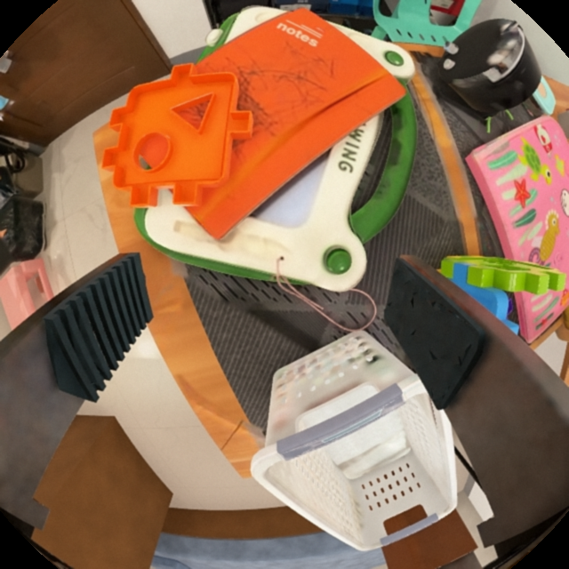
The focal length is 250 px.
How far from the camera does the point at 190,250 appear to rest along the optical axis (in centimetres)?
18.8

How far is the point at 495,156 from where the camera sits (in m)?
0.180

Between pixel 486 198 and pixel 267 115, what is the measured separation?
0.836 feet

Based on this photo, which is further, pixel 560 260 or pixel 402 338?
pixel 560 260

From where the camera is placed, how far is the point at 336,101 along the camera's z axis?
6.20 inches

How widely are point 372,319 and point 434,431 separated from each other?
0.403ft

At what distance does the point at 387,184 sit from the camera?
7.54 inches

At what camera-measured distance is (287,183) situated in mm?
182

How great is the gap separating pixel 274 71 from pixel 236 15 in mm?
120

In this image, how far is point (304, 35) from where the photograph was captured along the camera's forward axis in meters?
0.142

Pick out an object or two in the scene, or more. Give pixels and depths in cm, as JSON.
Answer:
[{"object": "black rounded appliance", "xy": [471, 86], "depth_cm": 13.8}, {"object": "white plastic basket", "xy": [342, 447], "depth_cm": 27.1}, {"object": "orange plastic toy", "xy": [202, 150], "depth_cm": 16.0}, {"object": "orange notebook", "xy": [297, 116], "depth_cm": 16.0}]

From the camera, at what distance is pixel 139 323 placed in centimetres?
7.1

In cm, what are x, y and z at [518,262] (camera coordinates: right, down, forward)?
(24.3, -2.3, 17.9)

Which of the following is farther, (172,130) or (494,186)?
(494,186)

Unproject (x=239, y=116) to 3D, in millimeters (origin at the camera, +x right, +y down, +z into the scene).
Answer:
(-32, -122, 151)

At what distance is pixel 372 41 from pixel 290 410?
13.63 inches

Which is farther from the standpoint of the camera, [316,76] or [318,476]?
[318,476]

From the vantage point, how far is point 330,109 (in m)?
0.159
